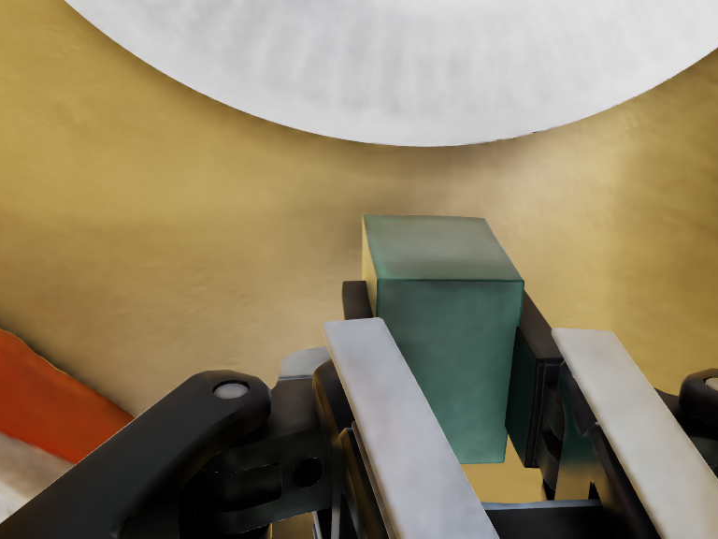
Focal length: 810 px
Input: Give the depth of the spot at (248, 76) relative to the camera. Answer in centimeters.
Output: 18.4 cm
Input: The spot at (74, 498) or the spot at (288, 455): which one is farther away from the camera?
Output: the spot at (288, 455)
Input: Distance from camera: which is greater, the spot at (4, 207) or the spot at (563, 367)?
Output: the spot at (4, 207)
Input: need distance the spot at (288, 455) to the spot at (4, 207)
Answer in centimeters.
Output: 12.8 cm
